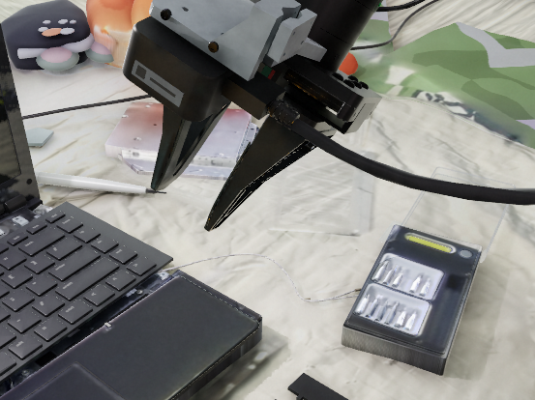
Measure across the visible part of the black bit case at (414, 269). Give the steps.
Physical span ≈ 6.5 cm
Edges: (378, 256), (470, 291)
Span in pixels = sqrt((470 - 378)^2 + (291 - 256)^2) = 98 px
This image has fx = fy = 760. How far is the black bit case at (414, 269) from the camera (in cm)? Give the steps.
Distance = focal length * physical span / span in pixels = 760 * 6.5 / 98 = 50.4 cm
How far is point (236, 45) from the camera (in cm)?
28.3
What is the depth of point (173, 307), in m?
0.503
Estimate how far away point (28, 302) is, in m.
0.513
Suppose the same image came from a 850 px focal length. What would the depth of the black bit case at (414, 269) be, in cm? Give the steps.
Distance = focal length * physical span / span in pixels = 850 * 6.5 / 98 = 56.4 cm
